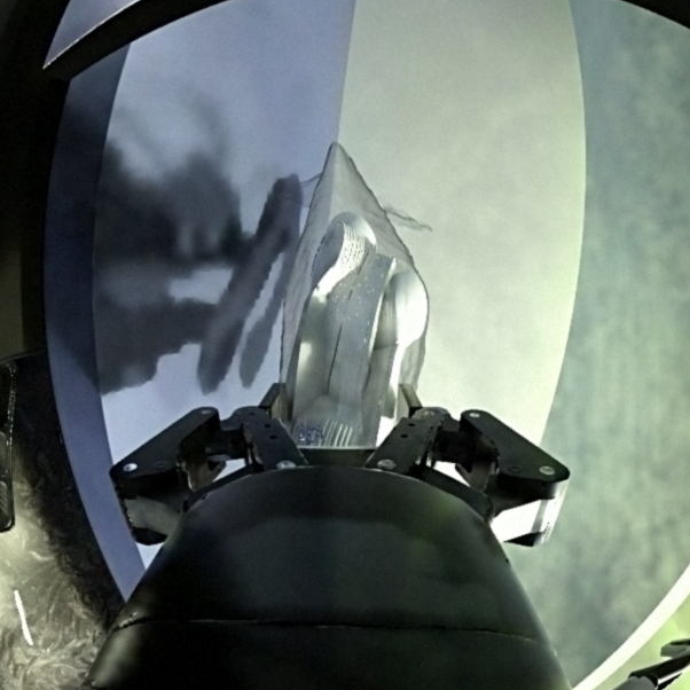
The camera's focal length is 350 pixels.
(1) please estimate depth for the point at (x=237, y=346)
Report lengths in inches. Number only.
Solution: 9.5
(2) The point at (x=10, y=222) — depth (inches)? Number only.
Solution: 6.7
(3) How long would a straight line from the point at (x=10, y=222) to the point at (x=457, y=125) be (inches)? Number only.
Solution: 16.6
(4) Distance of the point at (x=415, y=143) from the lens (inches)? Number only.
Solution: 12.7
(5) From where the camera sits, does the point at (x=96, y=219) lie nearer than the point at (x=457, y=125)?
Solution: yes
(6) Between the point at (x=193, y=334) and the point at (x=533, y=582), which is further from where the shot was taken?
Solution: point at (x=533, y=582)
(7) In the actual world, the point at (x=533, y=582) is how far from the point at (x=96, y=219) (inches)? Number only.
Solution: 16.0
(8) How far do you reckon the point at (x=193, y=334) is from the point at (x=237, y=346) (inches)? Number only.
Solution: 2.0
